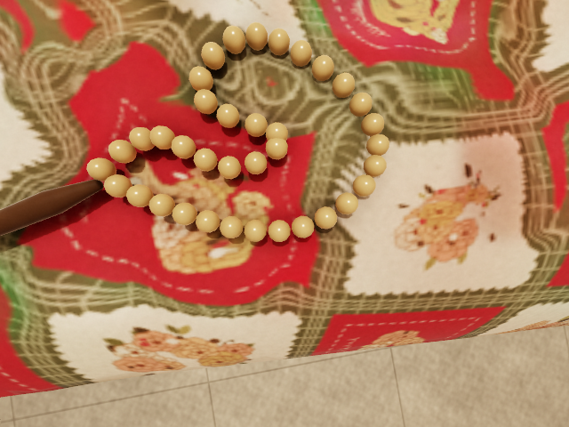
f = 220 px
how far away is the tan bead string at (205, 219) from the camera in this shot
(in cm) Digits only. 7.7
Depth of the spot at (188, 371) minus depth of the spot at (195, 248)? (in cm) Digits only. 61.9
Estimate the distance between the camera and the spot at (307, 132). (in cm) Digits only. 8.5
What depth would a depth sensor at the camera report for the spot at (52, 315)? (in cm) Digits only. 9.0
Find the depth of the spot at (371, 208). (in cm) Digits only. 8.5
More than 20 cm between the camera and the spot at (433, 228)? (Y/N) N.
Give the depth of the spot at (509, 28) relative to the camera. (in cm) Digits only. 9.9
